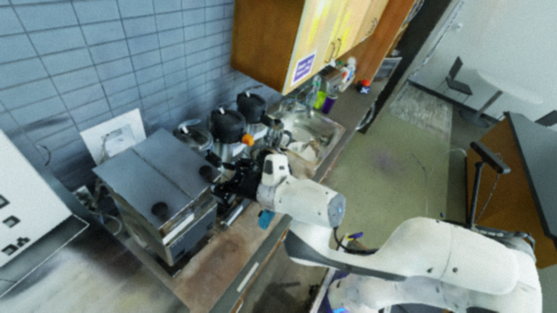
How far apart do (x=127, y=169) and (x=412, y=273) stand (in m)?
0.725

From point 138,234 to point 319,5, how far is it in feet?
3.354

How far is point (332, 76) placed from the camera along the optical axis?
1853 mm

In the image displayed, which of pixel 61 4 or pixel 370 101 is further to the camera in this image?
pixel 370 101

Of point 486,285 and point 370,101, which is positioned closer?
point 486,285

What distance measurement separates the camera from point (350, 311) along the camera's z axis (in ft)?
2.899

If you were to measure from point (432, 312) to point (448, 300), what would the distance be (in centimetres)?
67.4

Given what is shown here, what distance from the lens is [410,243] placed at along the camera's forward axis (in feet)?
1.437

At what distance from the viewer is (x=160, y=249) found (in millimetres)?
719

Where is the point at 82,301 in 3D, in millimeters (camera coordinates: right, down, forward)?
(-330, 243, 389)

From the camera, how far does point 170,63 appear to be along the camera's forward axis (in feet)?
2.606

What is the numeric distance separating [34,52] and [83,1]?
0.500 feet

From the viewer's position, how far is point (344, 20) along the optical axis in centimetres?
115.1

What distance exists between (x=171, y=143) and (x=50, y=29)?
0.355 m

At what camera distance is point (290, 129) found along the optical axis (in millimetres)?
1817

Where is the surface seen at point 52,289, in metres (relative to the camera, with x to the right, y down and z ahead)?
(-0.382, 0.225, 0.391)

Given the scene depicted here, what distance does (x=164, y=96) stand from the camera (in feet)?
2.772

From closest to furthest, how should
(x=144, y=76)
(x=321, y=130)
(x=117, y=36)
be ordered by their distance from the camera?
(x=117, y=36)
(x=144, y=76)
(x=321, y=130)

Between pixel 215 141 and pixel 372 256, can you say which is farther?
pixel 215 141

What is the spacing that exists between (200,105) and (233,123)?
23.4cm

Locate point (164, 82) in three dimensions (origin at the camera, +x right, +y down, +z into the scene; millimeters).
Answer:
(-401, -263, 816)

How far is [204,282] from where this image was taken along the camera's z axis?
0.866 meters

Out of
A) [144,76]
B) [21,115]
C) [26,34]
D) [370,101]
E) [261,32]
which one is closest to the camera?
[26,34]
